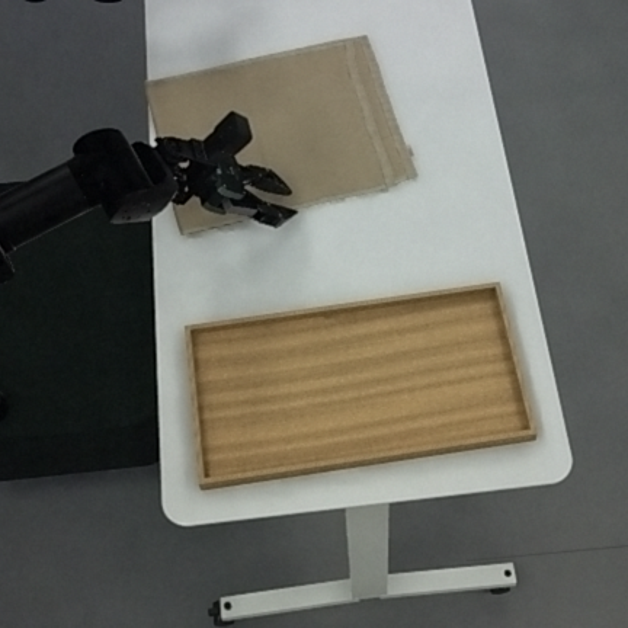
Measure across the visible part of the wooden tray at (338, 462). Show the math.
True span ~ 48.0 cm
Edge pixels: (199, 483), (531, 434)
Span in the image = sqrt((531 - 199)**2 + (483 - 434)**2) = 336 px
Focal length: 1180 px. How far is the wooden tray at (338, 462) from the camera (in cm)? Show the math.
Depth = focal length * true span / span in the image = 1180 * 48.0 / 336 = 168.6 cm
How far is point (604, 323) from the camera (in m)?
2.73
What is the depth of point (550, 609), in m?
2.39
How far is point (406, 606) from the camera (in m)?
2.39
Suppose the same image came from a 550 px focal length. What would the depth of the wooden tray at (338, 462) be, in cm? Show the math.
Depth = focal length * true span / span in the image = 550 * 48.0 / 336 = 78.6 cm
